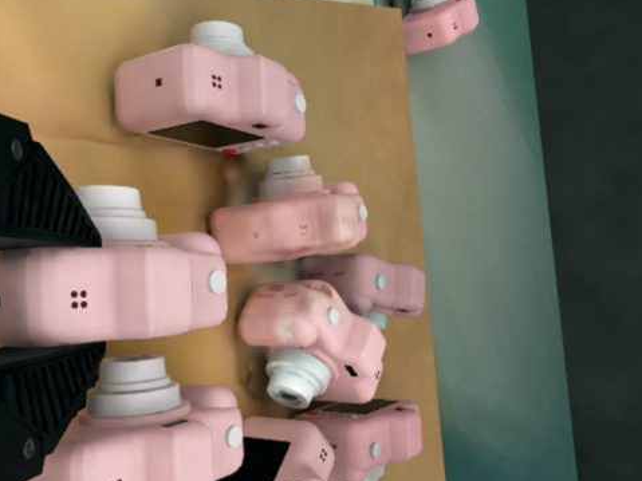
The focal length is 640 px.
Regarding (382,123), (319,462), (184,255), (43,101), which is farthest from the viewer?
(382,123)

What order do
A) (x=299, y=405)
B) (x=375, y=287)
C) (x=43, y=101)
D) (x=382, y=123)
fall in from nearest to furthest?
(x=43, y=101) → (x=299, y=405) → (x=375, y=287) → (x=382, y=123)

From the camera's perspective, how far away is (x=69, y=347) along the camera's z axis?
180mm

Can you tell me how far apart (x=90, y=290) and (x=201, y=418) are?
0.079 m

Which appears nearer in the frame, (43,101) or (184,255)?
(184,255)

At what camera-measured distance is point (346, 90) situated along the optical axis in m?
0.455

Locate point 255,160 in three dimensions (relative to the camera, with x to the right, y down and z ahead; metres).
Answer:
(-0.037, -0.045, 0.363)

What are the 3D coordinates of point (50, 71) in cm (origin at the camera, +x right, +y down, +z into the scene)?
(-10.6, -6.6, 25.9)

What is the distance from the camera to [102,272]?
0.190 metres

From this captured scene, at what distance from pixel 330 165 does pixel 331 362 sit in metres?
0.153

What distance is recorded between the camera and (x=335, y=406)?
38.7 centimetres

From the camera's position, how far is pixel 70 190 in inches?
7.29

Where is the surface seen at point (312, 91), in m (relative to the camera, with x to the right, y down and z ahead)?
(-0.005, -0.096, 0.418)

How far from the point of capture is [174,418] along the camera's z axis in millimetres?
234

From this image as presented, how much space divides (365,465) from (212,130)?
19.1 cm

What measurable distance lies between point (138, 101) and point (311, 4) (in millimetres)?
198

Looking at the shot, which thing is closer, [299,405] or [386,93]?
[299,405]

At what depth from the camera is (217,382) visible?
12.75 inches

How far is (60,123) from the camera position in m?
0.261

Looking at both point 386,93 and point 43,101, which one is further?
point 386,93

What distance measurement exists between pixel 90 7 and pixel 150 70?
45 millimetres

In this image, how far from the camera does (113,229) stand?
20.9 cm

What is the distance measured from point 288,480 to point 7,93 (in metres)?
0.196
